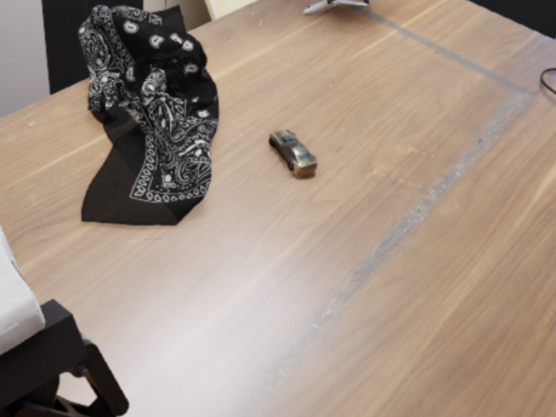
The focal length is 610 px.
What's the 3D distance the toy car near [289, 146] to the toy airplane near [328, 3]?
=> Roughly 16.1 inches in a straight line.
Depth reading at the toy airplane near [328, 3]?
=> That's 42.5 inches.
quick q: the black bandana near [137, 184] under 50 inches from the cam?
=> Yes.
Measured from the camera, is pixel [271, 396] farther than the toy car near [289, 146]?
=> No.
